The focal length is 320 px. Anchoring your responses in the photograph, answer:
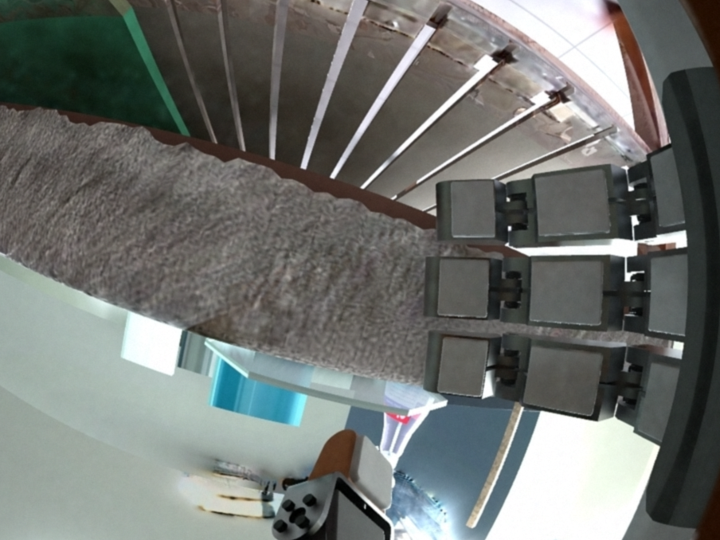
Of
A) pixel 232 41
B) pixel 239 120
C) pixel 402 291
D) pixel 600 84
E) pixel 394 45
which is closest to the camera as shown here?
pixel 402 291

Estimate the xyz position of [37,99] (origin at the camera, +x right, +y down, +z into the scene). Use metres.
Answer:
(-0.837, -0.447, 0.451)

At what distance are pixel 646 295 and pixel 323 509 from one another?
0.14 meters

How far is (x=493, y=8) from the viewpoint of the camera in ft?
1.79

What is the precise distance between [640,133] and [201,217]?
62.8 centimetres

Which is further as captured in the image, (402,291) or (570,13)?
(570,13)

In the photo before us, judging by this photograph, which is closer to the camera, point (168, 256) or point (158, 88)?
point (168, 256)

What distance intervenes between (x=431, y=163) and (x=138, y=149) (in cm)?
50.5

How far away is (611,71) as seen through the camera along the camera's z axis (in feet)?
1.83

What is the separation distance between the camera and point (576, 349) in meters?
0.11

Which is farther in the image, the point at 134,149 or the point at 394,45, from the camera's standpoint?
the point at 394,45

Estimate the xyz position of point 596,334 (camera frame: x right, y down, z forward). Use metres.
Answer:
(0.205, 0.056, 0.225)

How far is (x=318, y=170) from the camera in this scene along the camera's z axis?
0.74 metres

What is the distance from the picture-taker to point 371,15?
0.26m

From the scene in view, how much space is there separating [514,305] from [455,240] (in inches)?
1.65

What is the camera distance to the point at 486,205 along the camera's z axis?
0.14 meters

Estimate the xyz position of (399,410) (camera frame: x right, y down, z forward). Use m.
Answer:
(0.018, 0.065, 0.139)

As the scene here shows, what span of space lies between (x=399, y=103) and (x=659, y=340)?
0.47 metres

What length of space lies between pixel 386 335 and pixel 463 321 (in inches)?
2.00

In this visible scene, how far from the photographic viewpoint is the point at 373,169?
2.155ft

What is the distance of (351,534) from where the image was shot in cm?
7.0

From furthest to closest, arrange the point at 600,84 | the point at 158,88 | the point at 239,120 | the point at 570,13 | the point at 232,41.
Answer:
1. the point at 239,120
2. the point at 600,84
3. the point at 570,13
4. the point at 158,88
5. the point at 232,41

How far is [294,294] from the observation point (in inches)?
6.59
